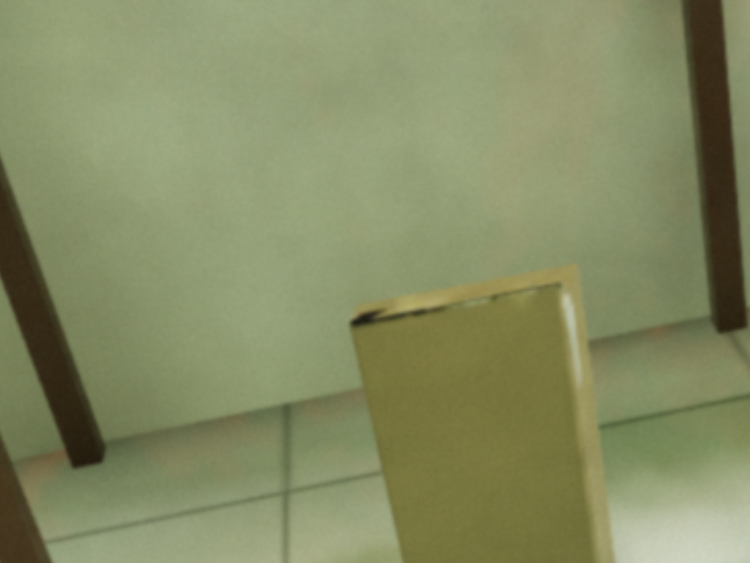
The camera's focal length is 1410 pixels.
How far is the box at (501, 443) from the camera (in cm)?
136.5
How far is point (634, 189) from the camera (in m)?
1.829
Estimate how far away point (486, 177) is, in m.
1.792
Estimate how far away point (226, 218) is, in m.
1.770
